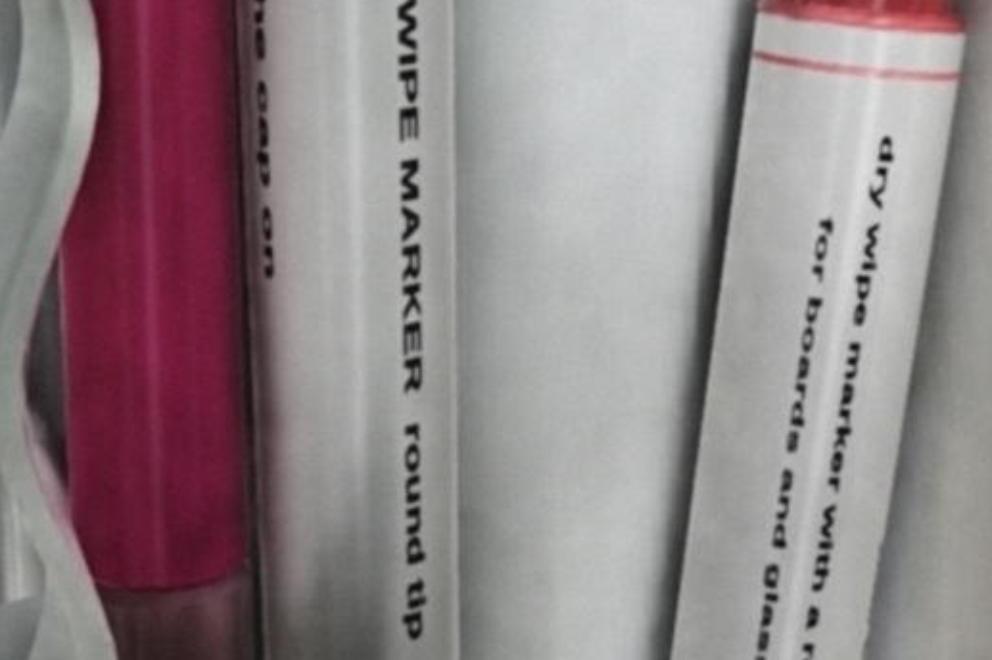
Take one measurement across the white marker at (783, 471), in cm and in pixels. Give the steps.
True span ≈ 1.6 cm
Opposite edges: (698, 460), (891, 485)
Apparent span = √((891 − 698)² + (485 − 460)²) = 195 px
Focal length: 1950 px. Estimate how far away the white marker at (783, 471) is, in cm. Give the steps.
Distance = focal length × true span ÷ apparent span = 1950 × 1.6 ÷ 195 = 16.0 cm
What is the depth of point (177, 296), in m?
0.143
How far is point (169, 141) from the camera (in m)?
0.140
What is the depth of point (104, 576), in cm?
14.9
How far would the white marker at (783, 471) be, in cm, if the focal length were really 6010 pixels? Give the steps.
Distance = focal length × true span ÷ apparent span = 6010 × 1.6 ÷ 195 = 49.3 cm
